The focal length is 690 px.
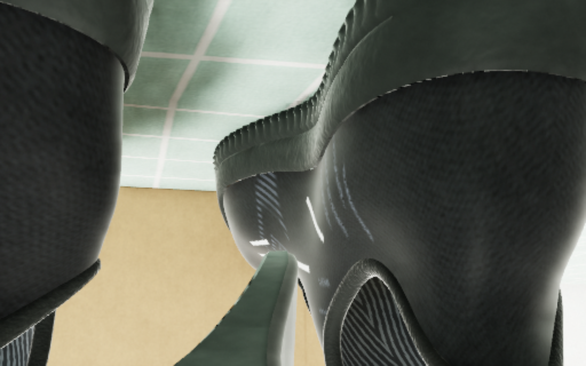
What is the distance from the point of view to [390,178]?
183 mm

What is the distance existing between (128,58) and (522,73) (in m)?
0.093

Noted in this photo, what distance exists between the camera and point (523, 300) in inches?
6.45

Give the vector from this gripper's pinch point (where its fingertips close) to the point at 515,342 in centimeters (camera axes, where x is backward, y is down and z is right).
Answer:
(-2.6, 1.6, 0.1)

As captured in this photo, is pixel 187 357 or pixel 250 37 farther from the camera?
pixel 250 37

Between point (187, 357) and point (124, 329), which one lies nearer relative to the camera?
point (187, 357)

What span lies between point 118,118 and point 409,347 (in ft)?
0.541

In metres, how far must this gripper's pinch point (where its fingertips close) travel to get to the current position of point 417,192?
0.048

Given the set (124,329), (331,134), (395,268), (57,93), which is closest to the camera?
(57,93)

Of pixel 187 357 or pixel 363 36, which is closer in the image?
pixel 187 357

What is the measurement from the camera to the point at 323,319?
0.783 feet

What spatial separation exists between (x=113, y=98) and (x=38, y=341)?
9.7 cm

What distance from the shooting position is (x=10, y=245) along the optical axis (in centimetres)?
14.3

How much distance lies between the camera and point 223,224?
0.430 m

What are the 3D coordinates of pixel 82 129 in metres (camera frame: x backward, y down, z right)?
(-0.145, -0.011, -0.044)

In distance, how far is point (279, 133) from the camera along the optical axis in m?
0.283

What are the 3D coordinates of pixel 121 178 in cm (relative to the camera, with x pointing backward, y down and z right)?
(-41.0, -0.2, -10.2)

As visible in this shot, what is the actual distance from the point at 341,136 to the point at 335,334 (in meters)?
0.070

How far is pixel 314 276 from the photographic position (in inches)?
9.75

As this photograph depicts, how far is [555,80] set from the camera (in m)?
0.165

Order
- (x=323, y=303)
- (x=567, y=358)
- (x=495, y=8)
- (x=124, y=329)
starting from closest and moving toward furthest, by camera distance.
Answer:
(x=495, y=8), (x=323, y=303), (x=124, y=329), (x=567, y=358)

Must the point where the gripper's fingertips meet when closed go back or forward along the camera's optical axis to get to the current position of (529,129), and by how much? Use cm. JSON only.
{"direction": "forward", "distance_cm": 2.8}

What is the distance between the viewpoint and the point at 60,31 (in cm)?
14.1

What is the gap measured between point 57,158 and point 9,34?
2.6cm

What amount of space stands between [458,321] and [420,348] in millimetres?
12

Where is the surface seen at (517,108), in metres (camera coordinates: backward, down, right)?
(-0.163, -0.018, 0.053)

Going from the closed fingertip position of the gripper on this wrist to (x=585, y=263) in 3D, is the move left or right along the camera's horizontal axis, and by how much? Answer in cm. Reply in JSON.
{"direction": "right", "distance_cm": 27.6}
